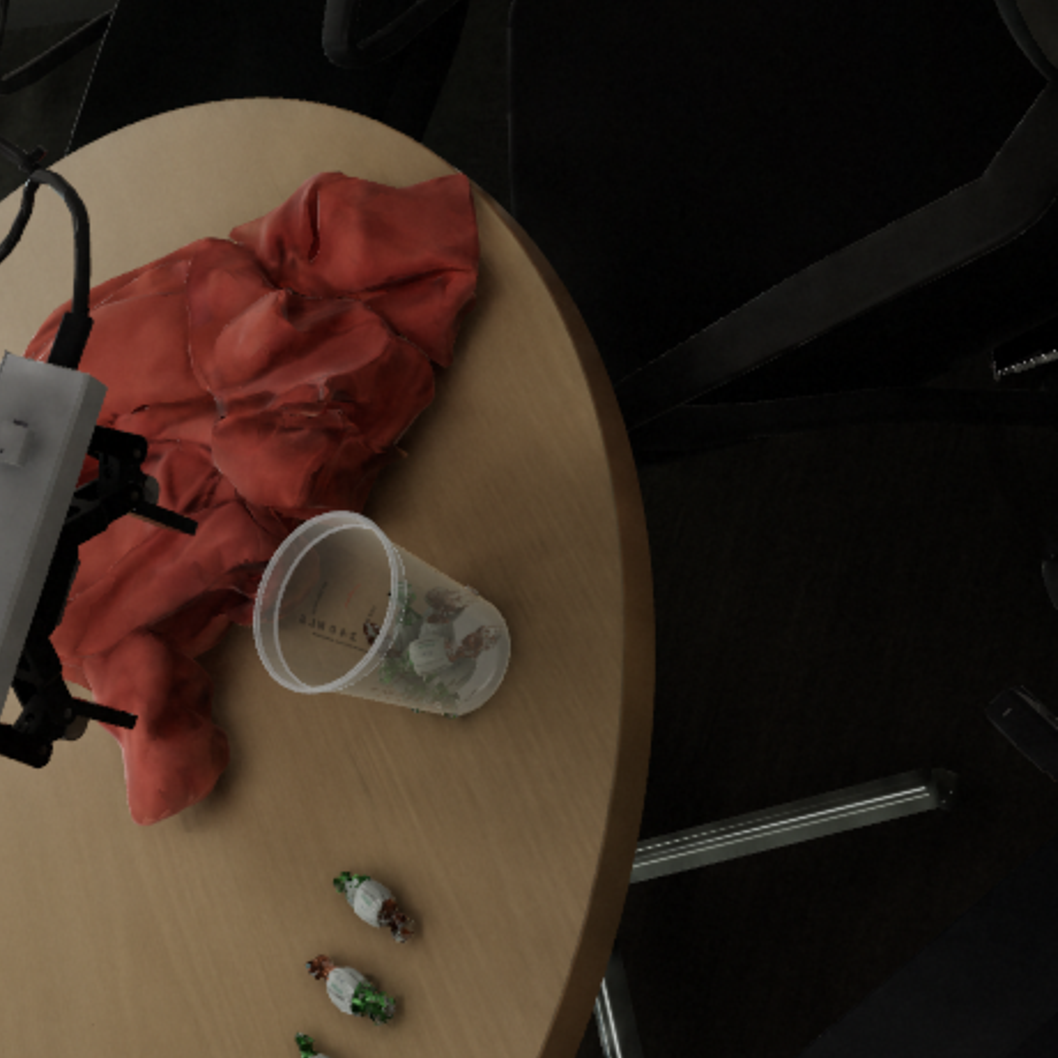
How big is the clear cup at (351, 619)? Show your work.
Real size ≈ 13.4 cm
Endpoints: (269, 563), (478, 707)
Size in the image = √((478 - 269)² + (707 - 563)²) = 254 px
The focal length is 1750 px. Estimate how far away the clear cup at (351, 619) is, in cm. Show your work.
Depth = focal length × real size / size in the image = 1750 × 13.4 / 254 = 92.3 cm
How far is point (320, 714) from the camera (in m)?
0.993
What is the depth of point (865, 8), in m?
1.193
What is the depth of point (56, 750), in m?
1.134
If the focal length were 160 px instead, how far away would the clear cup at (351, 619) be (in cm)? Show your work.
Depth = focal length × real size / size in the image = 160 × 13.4 / 254 = 8.4 cm
